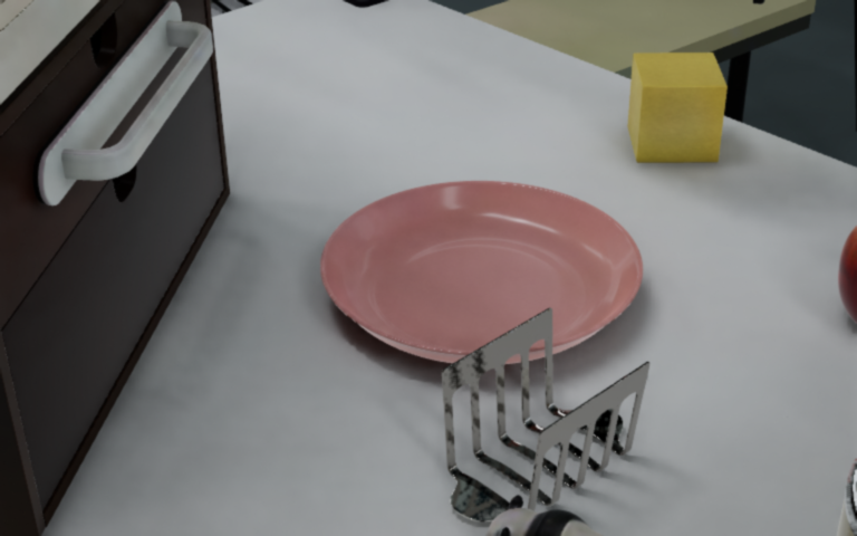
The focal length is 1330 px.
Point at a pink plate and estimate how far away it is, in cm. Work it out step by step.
Position in the image: (406, 277)
Opposite edges: (322, 283), (640, 255)
Size in pixels = √((640 - 322)² + (283 - 255)²) = 319 px
Actual size ≈ 19.7 cm
Distance = focal length · actual size / size in pixels = 1330 · 19.7 / 319 = 82.1 cm
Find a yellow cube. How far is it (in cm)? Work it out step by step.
Position in the image: (681, 112)
Opposite edges: (677, 52), (677, 162)
Size in pixels = 162 - 52 = 110 px
Actual size ≈ 8.3 cm
Distance = focal length · actual size / size in pixels = 1330 · 8.3 / 110 = 100.4 cm
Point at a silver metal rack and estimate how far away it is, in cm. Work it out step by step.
Position in the image: (482, 359)
Opposite edges: (495, 339), (580, 485)
Size in pixels = √((580 - 495)² + (485 - 339)²) = 169 px
Actual size ≈ 8.5 cm
Distance = focal length · actual size / size in pixels = 1330 · 8.5 / 169 = 66.9 cm
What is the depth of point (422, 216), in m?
0.889
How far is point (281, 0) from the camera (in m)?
1.254
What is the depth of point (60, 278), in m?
0.660
